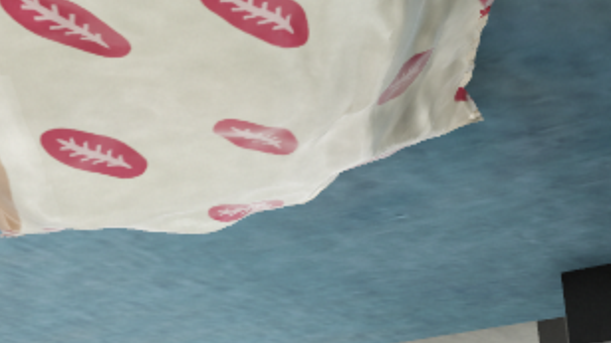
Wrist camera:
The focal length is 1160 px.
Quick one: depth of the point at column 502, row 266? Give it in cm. 33.1
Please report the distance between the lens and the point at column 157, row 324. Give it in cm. 37.6
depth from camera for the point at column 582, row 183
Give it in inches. 10.9
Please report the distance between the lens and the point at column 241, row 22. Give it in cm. 15.8
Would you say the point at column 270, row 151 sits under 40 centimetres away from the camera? Yes
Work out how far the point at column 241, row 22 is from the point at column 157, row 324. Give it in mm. 233
